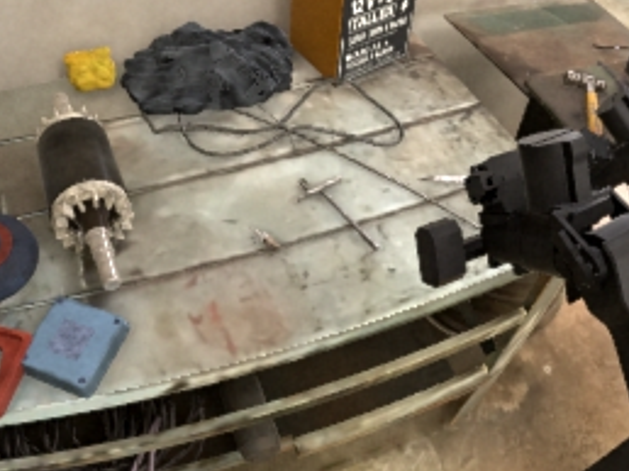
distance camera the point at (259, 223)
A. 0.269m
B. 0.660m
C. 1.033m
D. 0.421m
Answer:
C
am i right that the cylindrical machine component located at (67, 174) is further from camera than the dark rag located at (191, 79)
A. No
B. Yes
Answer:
A
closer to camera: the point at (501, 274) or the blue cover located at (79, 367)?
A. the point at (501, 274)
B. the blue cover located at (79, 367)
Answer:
B
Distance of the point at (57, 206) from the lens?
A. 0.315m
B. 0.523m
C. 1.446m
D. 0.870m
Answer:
D
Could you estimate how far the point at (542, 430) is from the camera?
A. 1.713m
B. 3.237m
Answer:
A
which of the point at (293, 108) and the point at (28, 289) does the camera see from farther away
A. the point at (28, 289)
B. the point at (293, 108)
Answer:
B
